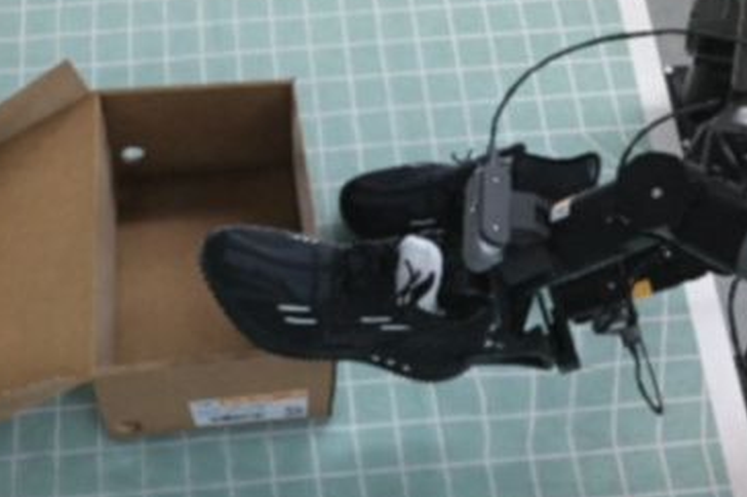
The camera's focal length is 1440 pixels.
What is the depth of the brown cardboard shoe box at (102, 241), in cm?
142.4
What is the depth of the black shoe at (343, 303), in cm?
126.0
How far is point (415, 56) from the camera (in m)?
1.600
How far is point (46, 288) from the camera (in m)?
1.353
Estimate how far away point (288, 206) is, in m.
1.498
